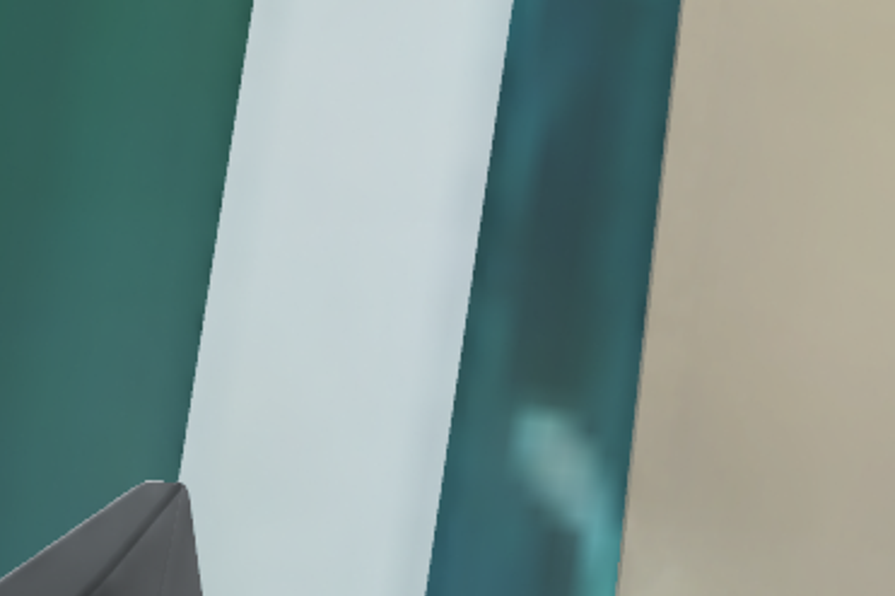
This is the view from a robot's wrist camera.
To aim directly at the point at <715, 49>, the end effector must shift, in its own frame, down.
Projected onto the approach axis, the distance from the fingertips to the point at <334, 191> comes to 12.6 cm.
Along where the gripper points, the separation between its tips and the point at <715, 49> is 14.6 cm.
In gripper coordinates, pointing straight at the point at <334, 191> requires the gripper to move down.
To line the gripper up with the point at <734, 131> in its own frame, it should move 1.2 cm right and 4.2 cm down.
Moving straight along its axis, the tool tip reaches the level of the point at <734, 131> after 14.1 cm.
